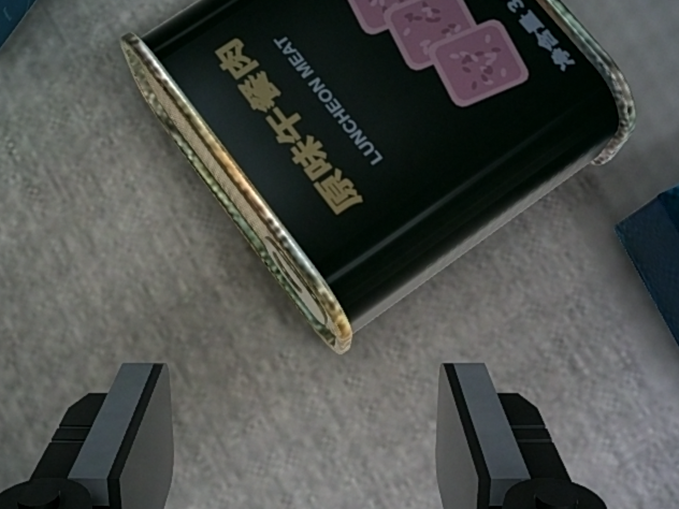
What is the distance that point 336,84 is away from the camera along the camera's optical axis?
234 mm

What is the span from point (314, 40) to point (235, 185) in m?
0.04

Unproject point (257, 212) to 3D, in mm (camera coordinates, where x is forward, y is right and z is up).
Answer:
(223, -19, 10)

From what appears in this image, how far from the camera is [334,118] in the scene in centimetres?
23.2

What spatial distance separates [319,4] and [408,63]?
1.05 inches

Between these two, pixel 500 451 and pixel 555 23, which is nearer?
pixel 500 451

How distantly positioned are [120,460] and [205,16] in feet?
0.47

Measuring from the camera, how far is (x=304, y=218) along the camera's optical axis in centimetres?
22.5

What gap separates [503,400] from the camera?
0.15 m

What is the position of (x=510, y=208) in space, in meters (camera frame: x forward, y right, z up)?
(0.241, 0.042, 0.011)

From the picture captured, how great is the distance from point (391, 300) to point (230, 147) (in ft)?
0.18

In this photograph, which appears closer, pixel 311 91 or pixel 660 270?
pixel 311 91

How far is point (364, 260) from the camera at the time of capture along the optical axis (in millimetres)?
224

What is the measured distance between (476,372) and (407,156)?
89mm

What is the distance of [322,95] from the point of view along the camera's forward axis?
234 millimetres

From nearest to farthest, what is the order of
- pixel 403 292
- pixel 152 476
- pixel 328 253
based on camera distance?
pixel 152 476 < pixel 328 253 < pixel 403 292

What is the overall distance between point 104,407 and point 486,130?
0.13 meters

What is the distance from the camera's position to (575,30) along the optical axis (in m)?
0.24

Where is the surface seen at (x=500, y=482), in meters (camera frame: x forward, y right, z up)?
(0.123, 0.020, -0.029)

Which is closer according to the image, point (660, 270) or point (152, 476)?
point (152, 476)

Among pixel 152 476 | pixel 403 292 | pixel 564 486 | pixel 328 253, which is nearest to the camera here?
pixel 564 486

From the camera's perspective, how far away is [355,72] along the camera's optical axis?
9.27 inches

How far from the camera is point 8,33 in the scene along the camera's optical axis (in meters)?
0.28
